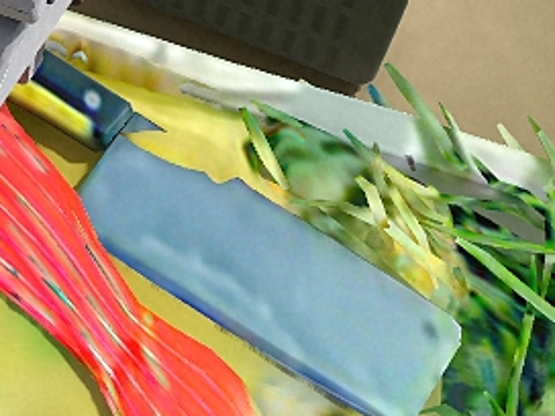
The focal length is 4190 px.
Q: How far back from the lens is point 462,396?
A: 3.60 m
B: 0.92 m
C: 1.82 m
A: C
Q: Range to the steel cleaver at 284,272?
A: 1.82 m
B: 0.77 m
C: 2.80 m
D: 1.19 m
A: A
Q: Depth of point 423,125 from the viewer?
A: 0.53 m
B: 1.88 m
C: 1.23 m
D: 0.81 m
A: B
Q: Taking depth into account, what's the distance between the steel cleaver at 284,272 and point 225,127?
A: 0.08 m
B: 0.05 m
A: A
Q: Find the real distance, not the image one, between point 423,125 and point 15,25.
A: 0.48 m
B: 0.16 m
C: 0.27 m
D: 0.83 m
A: C
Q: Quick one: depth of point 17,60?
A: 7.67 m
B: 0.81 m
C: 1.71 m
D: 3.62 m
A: C
